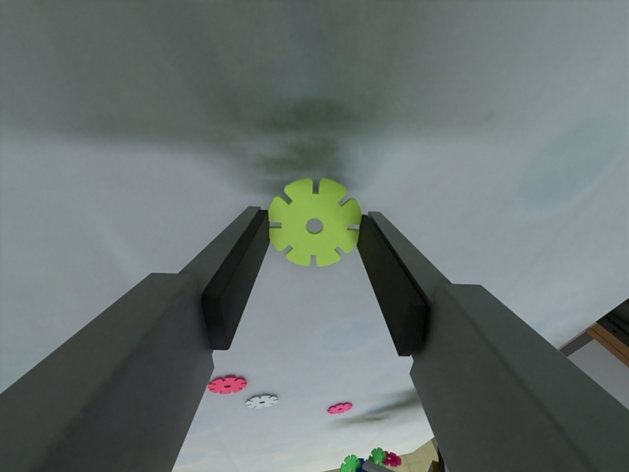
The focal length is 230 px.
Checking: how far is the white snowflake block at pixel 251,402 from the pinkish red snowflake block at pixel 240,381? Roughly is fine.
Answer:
5 cm.
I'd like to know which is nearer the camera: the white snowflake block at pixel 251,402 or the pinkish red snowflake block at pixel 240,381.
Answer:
The pinkish red snowflake block.
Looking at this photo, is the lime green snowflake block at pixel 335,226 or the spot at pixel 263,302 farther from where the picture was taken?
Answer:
The spot at pixel 263,302.
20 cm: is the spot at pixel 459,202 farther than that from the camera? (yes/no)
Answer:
No.
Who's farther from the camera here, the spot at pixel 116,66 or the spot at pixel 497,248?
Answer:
The spot at pixel 497,248.
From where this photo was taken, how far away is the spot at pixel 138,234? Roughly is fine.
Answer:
10 cm.
